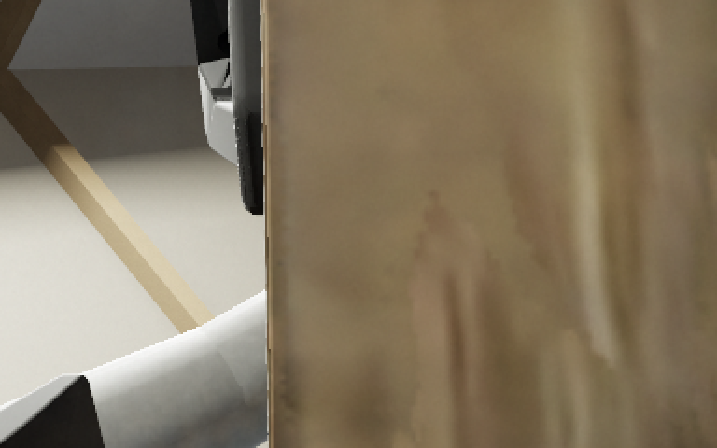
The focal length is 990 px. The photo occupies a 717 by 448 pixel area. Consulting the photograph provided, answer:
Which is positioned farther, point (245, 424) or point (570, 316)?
point (245, 424)

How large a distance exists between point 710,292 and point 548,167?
0.023 meters

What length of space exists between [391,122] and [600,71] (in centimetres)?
2.3

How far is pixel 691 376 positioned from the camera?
0.359 feet

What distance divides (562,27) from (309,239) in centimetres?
3.5

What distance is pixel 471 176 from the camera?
0.105 meters

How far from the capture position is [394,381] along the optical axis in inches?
4.40

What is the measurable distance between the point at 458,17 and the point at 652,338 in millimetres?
42

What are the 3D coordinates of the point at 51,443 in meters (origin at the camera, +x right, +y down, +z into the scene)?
(-0.031, 0.022, 0.106)

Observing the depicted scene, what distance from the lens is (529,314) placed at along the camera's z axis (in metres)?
0.109

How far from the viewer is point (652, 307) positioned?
0.107m

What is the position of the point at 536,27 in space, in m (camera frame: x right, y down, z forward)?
(0.018, -0.020, 0.100)

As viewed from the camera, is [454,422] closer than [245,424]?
Yes

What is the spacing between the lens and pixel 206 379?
18.88 inches

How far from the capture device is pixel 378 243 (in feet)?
0.353

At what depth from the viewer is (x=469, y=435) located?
0.371 ft

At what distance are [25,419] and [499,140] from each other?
55 millimetres

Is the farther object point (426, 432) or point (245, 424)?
point (245, 424)

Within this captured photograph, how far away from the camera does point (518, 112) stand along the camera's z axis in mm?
103

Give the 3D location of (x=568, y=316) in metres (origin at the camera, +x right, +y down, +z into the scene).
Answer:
(0.023, 0.010, 0.108)
